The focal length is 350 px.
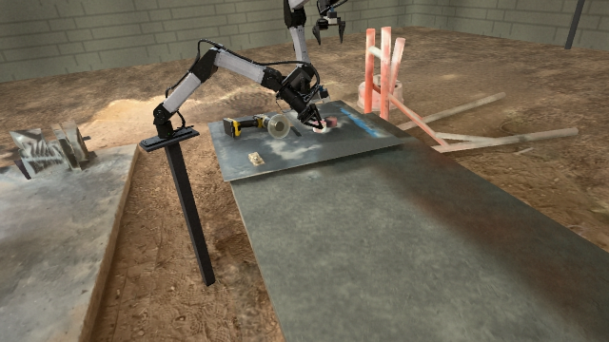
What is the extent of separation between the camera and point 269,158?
1.255m

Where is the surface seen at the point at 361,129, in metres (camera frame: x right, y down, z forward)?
(0.231, -0.169, 1.428)

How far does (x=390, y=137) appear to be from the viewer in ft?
4.413

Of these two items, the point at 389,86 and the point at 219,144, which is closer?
the point at 219,144

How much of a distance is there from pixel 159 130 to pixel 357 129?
80.1cm

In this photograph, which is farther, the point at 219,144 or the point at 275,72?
the point at 219,144

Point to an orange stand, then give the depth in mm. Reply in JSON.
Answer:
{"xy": [387, 93], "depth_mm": 2455}

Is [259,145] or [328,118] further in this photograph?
[328,118]

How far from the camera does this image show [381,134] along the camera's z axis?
1.374 meters

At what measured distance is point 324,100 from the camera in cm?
129.7

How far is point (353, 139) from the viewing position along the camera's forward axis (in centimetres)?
135.2

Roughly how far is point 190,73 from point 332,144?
22.96 inches

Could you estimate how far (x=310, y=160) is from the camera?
1.222 m

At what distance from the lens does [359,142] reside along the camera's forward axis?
132.6 cm

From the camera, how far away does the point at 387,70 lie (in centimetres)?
238.7

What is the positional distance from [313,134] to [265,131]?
0.213 metres

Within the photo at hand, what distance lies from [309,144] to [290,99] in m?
0.185

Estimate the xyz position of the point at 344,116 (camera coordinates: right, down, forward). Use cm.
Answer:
(18.2, -24.6, 157.2)
